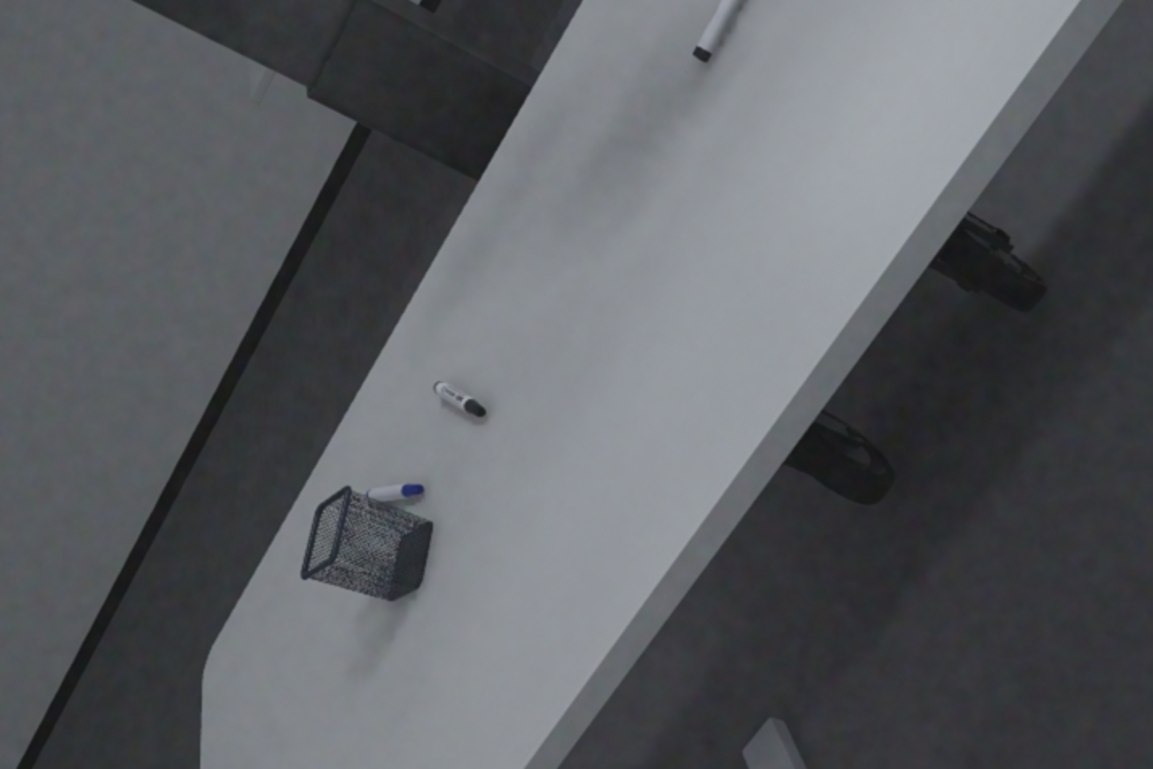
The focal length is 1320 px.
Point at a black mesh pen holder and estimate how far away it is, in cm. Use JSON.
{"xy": [409, 567], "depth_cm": 124.4}
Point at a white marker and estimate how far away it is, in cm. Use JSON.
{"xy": [725, 10], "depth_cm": 110.1}
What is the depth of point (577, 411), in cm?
109.9
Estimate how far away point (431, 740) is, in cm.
111.3
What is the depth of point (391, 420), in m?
1.49
